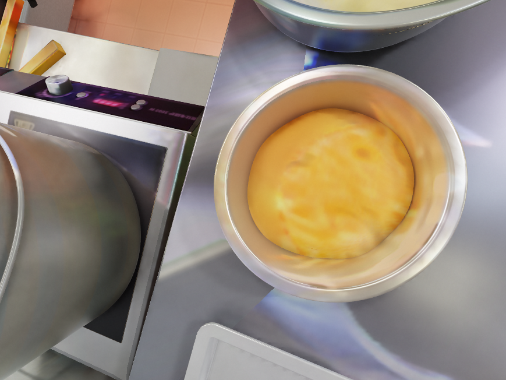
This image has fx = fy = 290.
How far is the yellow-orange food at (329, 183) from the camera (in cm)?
27.0
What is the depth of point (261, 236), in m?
0.296
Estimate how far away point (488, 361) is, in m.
0.281
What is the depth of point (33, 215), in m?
0.253
